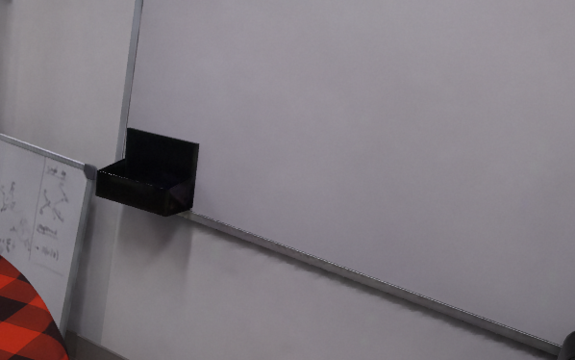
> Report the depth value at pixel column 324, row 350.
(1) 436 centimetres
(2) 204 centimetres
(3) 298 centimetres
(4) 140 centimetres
4
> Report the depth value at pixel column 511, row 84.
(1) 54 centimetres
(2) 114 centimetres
2
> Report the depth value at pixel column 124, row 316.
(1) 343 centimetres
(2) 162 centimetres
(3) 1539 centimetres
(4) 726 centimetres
2
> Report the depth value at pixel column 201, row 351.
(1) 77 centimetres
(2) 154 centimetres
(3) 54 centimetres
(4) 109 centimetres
2
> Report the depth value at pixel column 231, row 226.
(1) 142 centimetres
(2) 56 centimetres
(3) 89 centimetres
1
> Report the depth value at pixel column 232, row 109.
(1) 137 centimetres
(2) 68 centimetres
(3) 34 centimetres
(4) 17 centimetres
1
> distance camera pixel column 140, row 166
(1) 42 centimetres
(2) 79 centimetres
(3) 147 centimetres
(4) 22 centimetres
3
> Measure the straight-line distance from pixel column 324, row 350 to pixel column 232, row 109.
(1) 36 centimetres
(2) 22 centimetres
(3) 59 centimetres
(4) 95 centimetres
3
